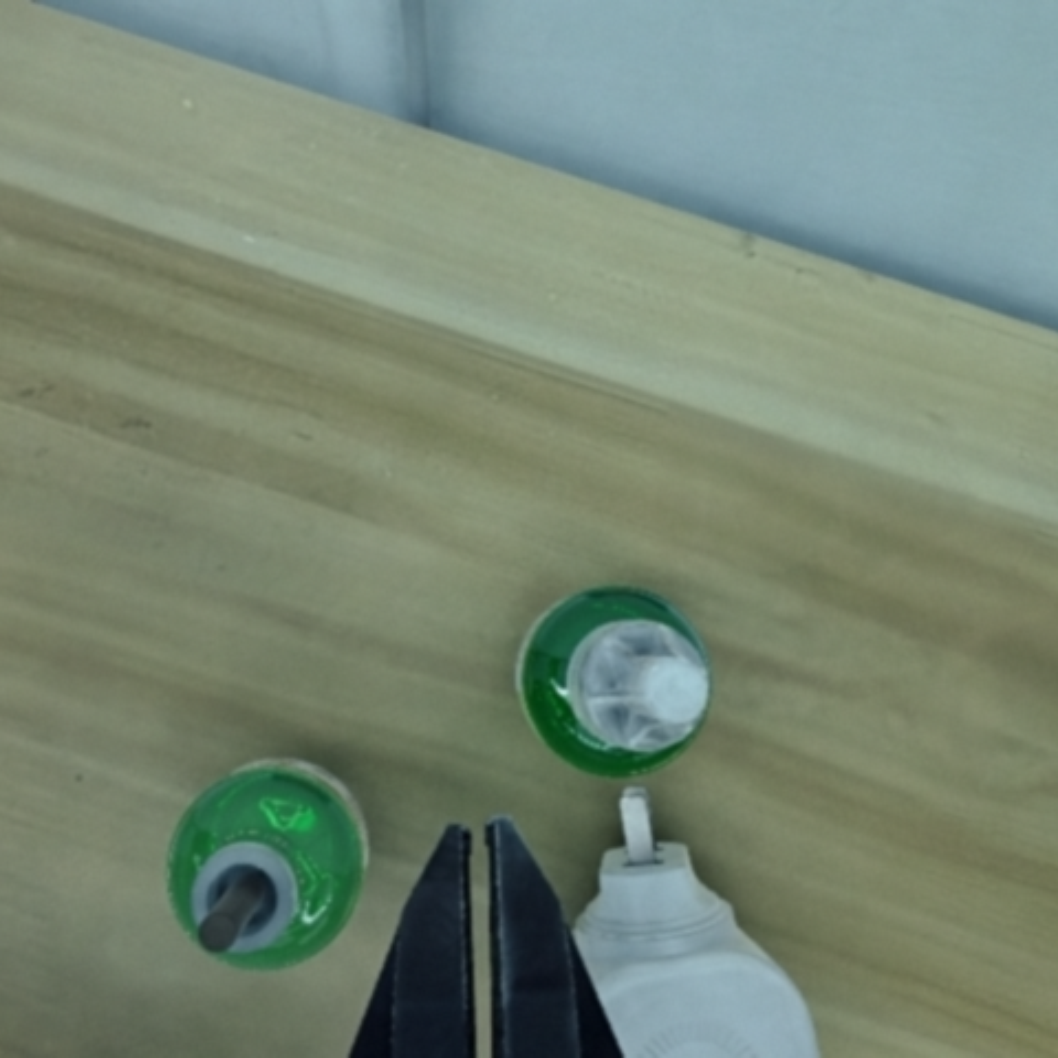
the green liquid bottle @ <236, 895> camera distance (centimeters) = 18
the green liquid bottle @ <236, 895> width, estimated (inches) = 2
